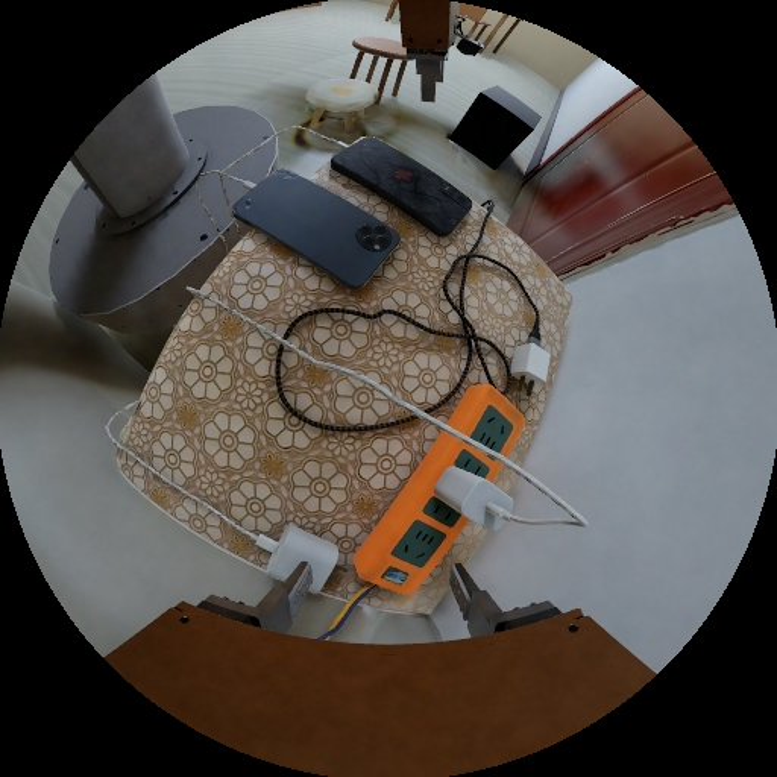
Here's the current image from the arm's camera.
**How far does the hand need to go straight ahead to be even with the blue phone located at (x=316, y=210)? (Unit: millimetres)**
23 millimetres

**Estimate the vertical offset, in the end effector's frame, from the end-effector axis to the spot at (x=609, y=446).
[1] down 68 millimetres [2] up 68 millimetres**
[2] up 68 millimetres

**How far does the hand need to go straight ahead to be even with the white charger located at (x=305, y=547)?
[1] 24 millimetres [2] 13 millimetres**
[1] 24 millimetres

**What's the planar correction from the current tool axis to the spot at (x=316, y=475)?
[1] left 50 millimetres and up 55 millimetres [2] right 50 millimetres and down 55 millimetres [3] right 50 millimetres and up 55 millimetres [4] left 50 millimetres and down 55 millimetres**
[1] left 50 millimetres and up 55 millimetres

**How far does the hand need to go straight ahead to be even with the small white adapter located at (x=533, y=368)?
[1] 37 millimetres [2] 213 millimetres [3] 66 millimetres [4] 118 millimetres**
[3] 66 millimetres

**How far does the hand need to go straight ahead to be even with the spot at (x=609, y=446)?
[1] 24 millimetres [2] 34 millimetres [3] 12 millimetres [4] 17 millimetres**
[2] 34 millimetres

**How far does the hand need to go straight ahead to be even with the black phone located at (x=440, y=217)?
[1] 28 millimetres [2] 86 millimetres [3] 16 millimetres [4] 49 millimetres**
[4] 49 millimetres

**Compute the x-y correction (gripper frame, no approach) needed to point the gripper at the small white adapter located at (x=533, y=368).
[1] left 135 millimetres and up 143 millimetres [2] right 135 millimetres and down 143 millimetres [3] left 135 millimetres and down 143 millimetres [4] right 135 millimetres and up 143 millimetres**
[4] right 135 millimetres and up 143 millimetres

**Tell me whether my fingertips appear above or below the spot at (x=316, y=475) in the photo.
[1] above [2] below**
[2] below

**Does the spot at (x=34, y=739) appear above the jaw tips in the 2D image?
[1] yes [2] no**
[2] no

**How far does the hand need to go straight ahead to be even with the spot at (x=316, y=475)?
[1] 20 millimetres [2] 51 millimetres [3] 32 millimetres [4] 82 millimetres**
[2] 51 millimetres

